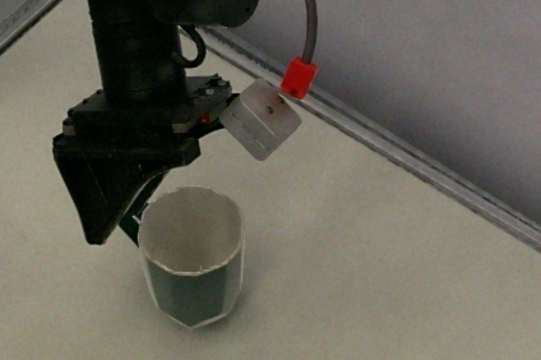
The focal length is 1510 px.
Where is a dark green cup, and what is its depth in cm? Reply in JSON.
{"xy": [200, 254], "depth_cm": 128.9}
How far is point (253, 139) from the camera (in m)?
0.977
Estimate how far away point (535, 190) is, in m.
1.369
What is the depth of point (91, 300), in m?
1.280
